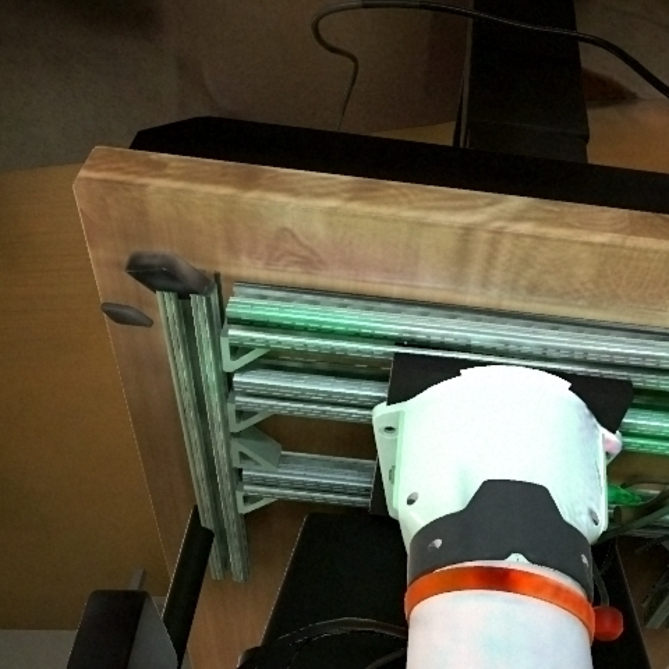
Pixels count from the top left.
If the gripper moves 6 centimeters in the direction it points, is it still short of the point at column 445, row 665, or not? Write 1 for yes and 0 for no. 1
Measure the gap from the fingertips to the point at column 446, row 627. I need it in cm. 37.3 centimeters
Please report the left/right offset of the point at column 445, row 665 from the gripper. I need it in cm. 1.3 centimeters to the right
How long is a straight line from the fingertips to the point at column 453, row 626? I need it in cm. 37.1 centimeters
